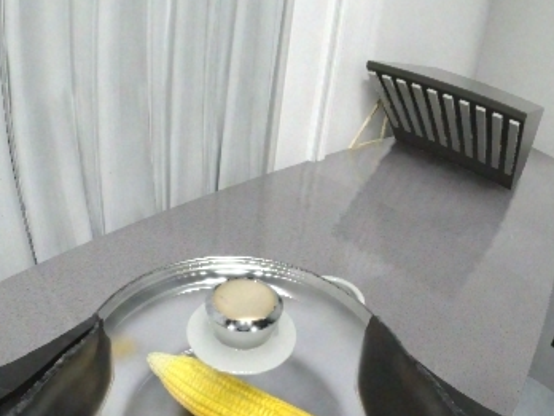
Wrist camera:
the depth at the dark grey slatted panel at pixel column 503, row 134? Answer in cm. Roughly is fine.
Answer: 84 centimeters
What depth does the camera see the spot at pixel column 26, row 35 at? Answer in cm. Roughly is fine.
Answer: 40 centimeters
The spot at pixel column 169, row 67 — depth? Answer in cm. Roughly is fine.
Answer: 61 centimeters
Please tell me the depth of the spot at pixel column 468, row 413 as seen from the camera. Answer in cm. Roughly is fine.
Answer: 7 centimeters
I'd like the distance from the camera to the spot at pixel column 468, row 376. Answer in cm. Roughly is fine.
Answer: 42 centimeters
